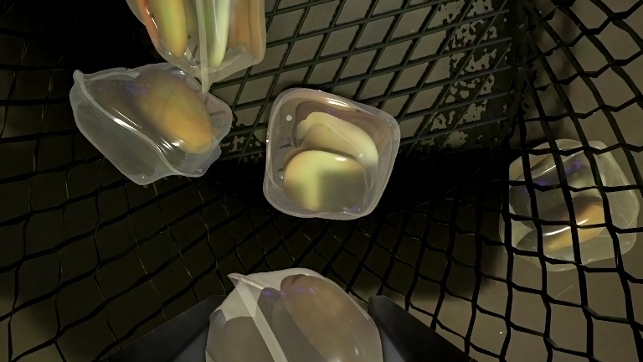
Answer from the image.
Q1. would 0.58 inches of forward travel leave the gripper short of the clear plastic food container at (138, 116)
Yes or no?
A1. Yes

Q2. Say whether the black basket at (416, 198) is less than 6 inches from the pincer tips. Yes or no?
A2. Yes

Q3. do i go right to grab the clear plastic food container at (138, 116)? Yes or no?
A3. No

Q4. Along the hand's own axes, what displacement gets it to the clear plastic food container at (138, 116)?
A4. Left 1.7 inches, up 1.4 inches, forward 1.2 inches

